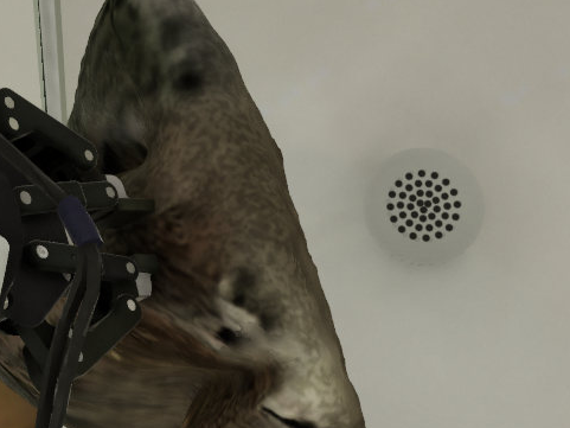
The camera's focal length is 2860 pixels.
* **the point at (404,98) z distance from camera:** 258cm.
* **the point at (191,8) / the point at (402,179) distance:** 123cm.
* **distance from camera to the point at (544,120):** 258cm.
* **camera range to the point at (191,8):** 133cm.
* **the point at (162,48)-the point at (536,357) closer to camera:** The point at (162,48).
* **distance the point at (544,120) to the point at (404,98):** 13cm.
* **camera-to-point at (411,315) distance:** 252cm.
